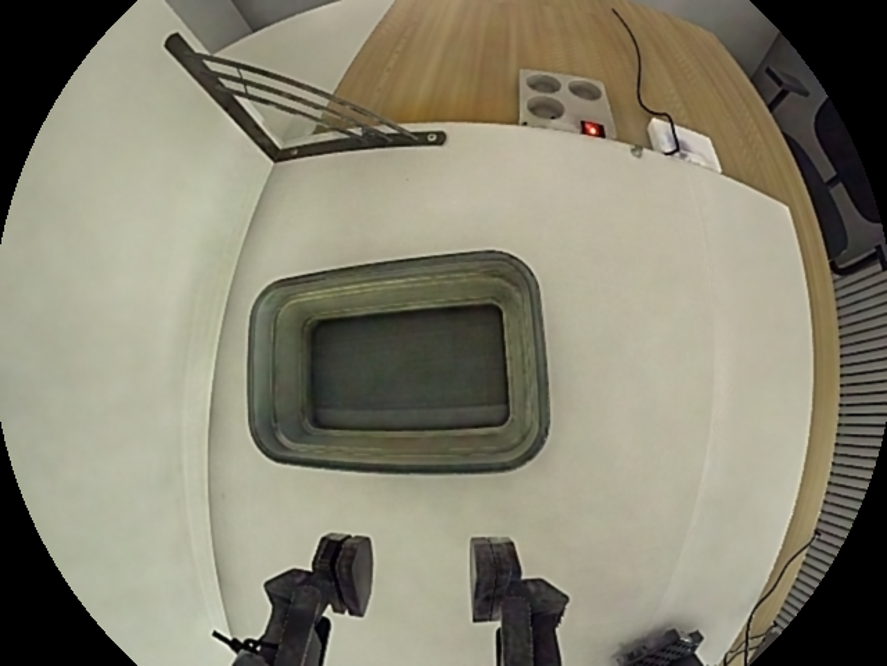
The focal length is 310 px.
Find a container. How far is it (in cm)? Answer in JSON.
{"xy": [442, 401], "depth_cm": 20.3}
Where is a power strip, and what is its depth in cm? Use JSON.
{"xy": [567, 114], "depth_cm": 22.9}
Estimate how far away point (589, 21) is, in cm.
28.4
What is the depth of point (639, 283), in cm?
19.8
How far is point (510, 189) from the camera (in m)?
0.23
